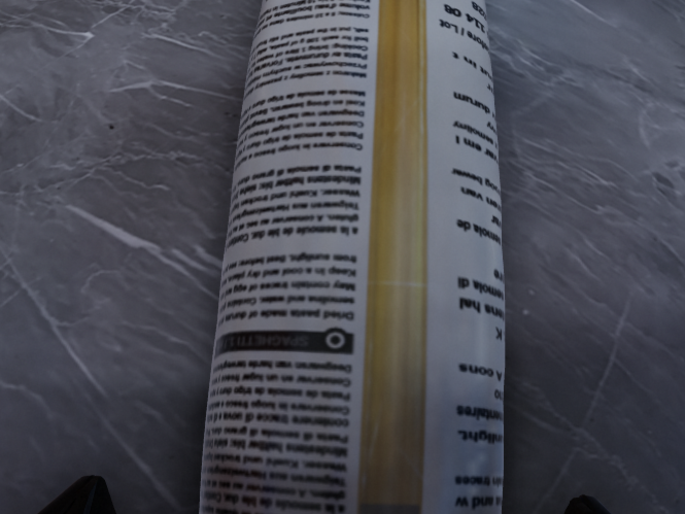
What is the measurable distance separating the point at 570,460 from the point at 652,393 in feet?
0.101

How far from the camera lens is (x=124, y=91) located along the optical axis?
174mm

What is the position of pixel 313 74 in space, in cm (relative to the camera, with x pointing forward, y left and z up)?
(13.5, 0.7, 4.2)

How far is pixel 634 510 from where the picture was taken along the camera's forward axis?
0.132 meters

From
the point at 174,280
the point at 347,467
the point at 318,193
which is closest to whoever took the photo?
the point at 347,467

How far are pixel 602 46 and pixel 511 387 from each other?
0.127 m

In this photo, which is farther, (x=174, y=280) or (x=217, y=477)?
(x=174, y=280)

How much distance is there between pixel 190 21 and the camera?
0.611 feet

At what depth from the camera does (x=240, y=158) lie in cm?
13.6

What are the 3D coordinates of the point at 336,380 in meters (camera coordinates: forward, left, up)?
(0.108, 0.001, -0.023)

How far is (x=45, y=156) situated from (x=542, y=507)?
0.551ft

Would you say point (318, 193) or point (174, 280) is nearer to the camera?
point (318, 193)

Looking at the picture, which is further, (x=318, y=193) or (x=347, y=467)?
(x=318, y=193)

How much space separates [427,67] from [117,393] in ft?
0.362

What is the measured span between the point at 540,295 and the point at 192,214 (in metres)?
0.096

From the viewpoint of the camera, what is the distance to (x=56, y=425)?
13.5cm

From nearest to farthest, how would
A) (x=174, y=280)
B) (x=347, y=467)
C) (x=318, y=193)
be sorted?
(x=347, y=467) < (x=318, y=193) < (x=174, y=280)

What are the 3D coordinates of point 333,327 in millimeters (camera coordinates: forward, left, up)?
(112, 2, -13)

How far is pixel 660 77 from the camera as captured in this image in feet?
0.614

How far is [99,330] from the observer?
0.145 metres

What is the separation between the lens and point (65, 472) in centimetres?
13.1

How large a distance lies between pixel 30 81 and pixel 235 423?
5.45 inches

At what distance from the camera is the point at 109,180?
16.2 cm
